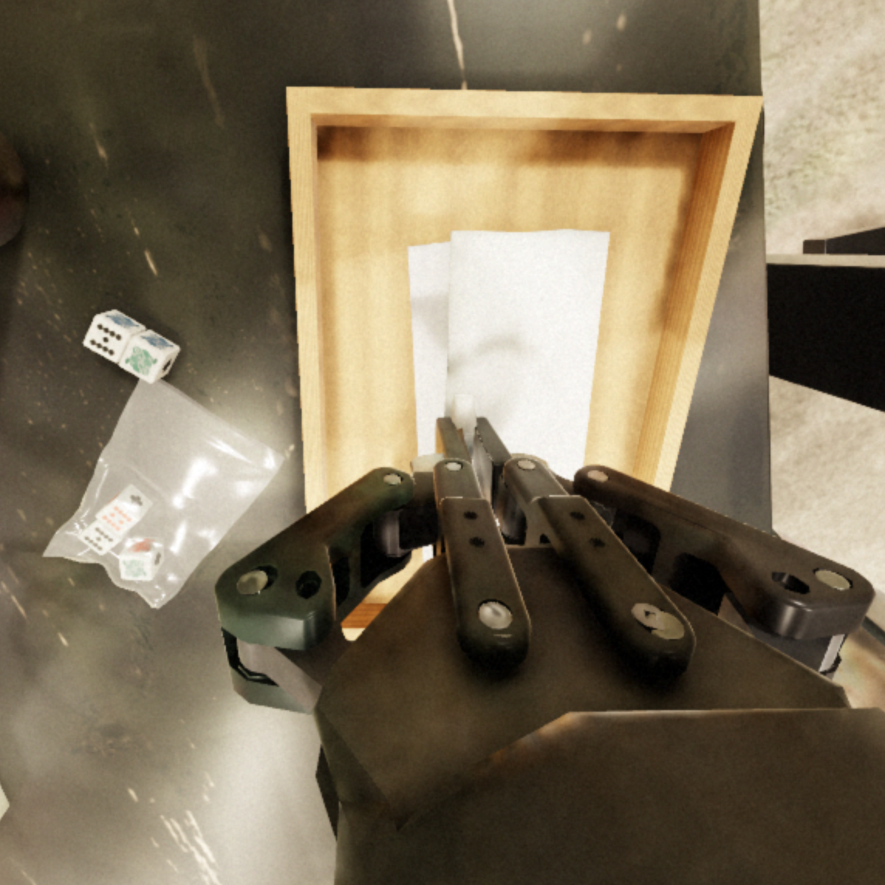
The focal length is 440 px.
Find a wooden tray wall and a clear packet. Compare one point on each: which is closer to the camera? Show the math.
Wooden tray wall: pixel (721, 175), depth ≈ 16.6 cm
Clear packet: pixel (177, 461), depth ≈ 21.0 cm
Compare the depths: 16.6 < 21.0
Closer: wooden tray wall
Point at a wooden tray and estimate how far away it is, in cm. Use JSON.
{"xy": [621, 180], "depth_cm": 18.1}
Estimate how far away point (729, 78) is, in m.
0.178
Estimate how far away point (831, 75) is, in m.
0.515
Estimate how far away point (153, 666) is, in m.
0.267
